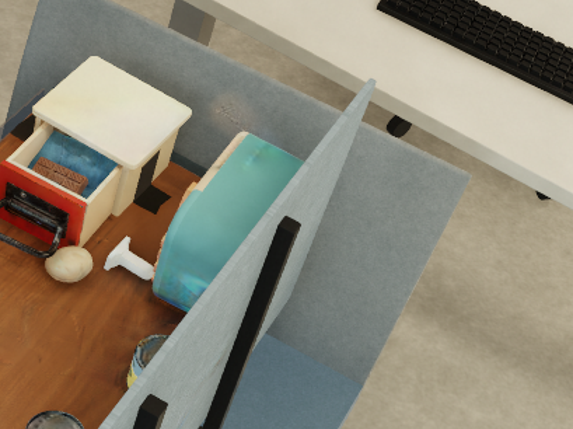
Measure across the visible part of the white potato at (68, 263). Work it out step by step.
Actual span ≈ 5.5 cm
Opposite edges: (45, 263), (92, 263)
Span in pixels = 92 - 45 = 47 px
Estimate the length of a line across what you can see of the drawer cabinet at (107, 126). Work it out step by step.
Actual span ≈ 17.7 cm
Opposite edges: (56, 86), (163, 170)
Span in pixels = sqrt((163 - 56)^2 + (170 - 86)^2) = 136 px
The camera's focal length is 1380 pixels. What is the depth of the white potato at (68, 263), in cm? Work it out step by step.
Depth = focal length * actual span / span in pixels = 1380 * 5.5 / 47 = 161.5 cm
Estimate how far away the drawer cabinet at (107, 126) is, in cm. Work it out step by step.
Depth = focal length * actual span / span in pixels = 1380 * 17.7 / 136 = 179.6 cm
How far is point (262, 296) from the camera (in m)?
1.564
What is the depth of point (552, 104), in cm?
212.9
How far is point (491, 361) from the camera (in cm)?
276.0
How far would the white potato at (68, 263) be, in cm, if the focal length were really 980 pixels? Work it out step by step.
Depth = focal length * actual span / span in pixels = 980 * 5.5 / 47 = 114.7 cm
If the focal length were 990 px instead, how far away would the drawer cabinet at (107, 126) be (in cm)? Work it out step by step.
Depth = focal length * actual span / span in pixels = 990 * 17.7 / 136 = 128.8 cm
